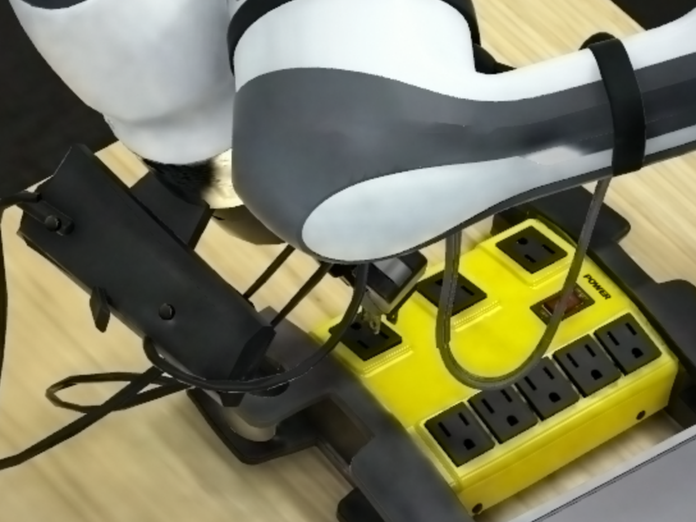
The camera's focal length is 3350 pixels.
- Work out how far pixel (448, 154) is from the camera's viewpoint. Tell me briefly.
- In camera coordinates, pixel (448, 154) has a depth of 4.2 feet.
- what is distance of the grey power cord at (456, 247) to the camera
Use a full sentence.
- The camera's distance to the grey power cord at (456, 247) comes out to 5.1 feet.
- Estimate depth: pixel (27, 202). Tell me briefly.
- Along the camera's viewing axis, pixel (27, 202) is 4.9 feet out.
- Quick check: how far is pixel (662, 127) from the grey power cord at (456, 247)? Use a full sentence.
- Measured in 3D, the distance from pixel (662, 127) to the grey power cord at (456, 247) is 0.9 feet.
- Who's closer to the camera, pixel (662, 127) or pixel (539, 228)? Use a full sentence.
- Between pixel (539, 228) and pixel (662, 127), the nearer to the camera turns out to be pixel (662, 127).
